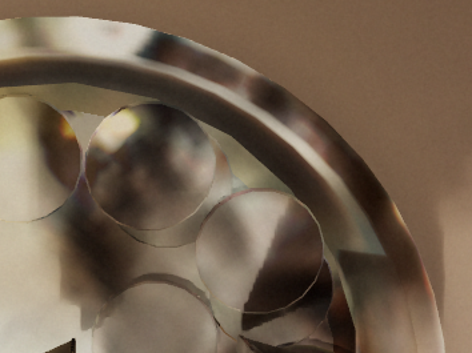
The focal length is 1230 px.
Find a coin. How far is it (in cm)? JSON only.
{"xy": [155, 340], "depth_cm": 24.0}
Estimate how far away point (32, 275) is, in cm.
24.0
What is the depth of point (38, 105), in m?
0.231
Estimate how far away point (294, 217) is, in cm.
23.4
